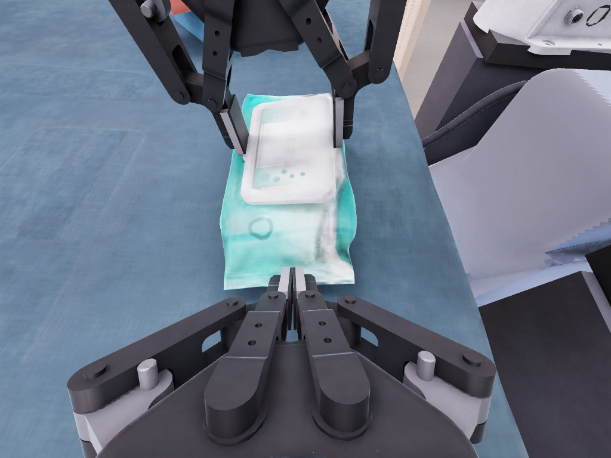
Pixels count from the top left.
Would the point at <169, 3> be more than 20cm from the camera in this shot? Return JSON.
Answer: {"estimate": false}
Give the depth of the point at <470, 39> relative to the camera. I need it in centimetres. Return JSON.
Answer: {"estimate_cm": 41.1}
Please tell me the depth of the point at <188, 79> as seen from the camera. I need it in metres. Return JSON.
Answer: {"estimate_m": 0.145}
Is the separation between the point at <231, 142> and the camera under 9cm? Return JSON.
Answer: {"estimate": false}
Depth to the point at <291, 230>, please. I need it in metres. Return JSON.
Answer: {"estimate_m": 0.159}
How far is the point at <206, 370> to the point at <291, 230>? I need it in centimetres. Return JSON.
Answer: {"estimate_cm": 9.9}
